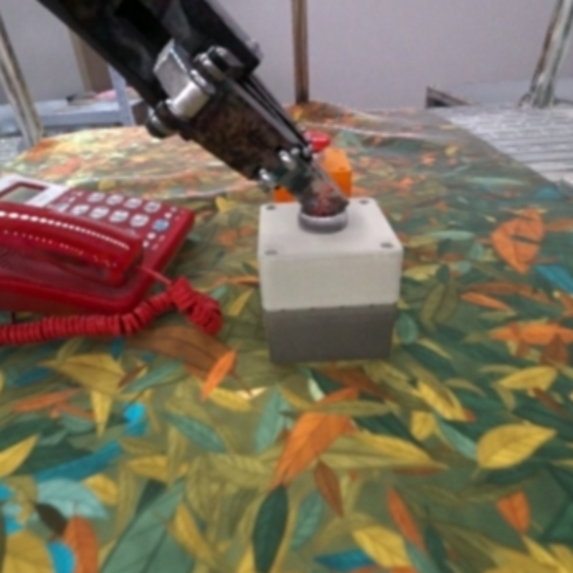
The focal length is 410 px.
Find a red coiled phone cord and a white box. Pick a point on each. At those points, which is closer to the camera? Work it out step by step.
Red coiled phone cord: at (66, 327), depth: about 27.5 cm
White box: at (352, 294), depth: about 22.0 cm
Comparison: 22.0 < 27.5
Answer: white box
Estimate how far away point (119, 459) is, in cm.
20.0
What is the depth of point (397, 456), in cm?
19.2
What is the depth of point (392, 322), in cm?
23.1
